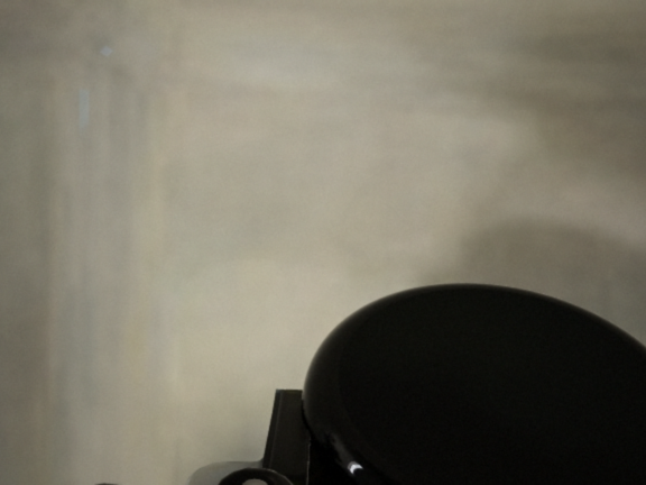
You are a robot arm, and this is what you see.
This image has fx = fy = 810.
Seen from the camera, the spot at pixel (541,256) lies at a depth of 31.6 cm.
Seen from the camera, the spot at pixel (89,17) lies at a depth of 31.2 cm.
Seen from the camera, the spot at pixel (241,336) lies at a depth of 35.7 cm.
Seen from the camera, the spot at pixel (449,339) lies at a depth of 15.6 cm.
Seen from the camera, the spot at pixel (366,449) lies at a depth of 13.1 cm.
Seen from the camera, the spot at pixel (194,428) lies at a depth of 37.2 cm.
